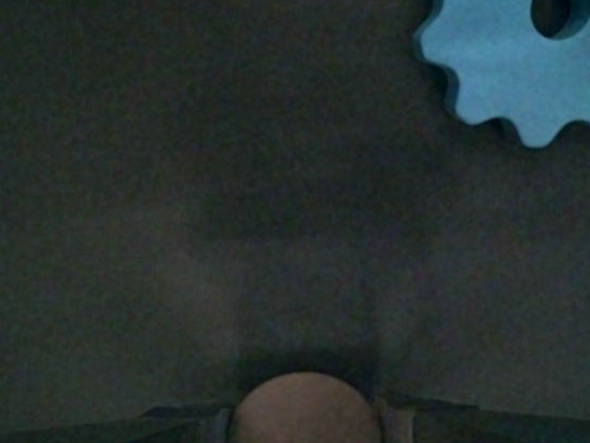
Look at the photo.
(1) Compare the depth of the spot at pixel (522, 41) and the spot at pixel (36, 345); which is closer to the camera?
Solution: The spot at pixel (522, 41)
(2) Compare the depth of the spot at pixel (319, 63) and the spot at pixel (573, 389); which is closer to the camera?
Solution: The spot at pixel (319, 63)
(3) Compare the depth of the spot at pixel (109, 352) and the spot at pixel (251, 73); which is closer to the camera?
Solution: The spot at pixel (251, 73)
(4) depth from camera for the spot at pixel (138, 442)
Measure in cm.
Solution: 6.9 cm
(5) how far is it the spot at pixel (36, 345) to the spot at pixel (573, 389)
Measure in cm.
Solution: 13.9 cm
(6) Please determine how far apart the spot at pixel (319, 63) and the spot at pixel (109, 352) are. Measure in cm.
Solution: 8.8 cm
